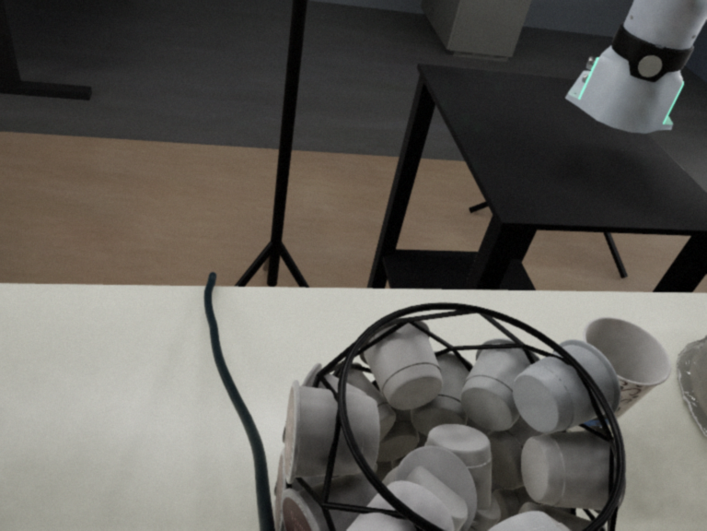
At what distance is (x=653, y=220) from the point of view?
104.1 cm

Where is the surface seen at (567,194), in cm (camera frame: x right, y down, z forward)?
(38.6, -12.9, 106.1)

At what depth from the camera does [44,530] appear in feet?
1.532

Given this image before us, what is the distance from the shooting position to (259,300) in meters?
0.690

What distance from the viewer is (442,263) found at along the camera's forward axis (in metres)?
1.755

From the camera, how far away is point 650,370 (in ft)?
1.933

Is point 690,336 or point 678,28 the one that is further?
point 678,28

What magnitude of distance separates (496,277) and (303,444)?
83.4cm

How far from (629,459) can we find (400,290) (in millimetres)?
312

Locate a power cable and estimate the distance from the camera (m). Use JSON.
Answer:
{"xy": [263, 498], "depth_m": 0.351}

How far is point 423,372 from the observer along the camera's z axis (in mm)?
357

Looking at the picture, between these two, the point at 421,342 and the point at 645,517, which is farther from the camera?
the point at 645,517

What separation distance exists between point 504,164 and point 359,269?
3.420ft

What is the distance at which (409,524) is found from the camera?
249 mm

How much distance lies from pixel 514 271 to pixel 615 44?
2.964 feet

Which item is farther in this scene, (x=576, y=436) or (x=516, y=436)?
(x=516, y=436)

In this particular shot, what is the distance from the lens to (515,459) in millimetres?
363

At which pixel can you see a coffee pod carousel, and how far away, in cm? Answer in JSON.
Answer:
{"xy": [436, 477], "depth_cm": 32.3}

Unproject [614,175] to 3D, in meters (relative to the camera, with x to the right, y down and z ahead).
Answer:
(0.506, -0.174, 1.143)
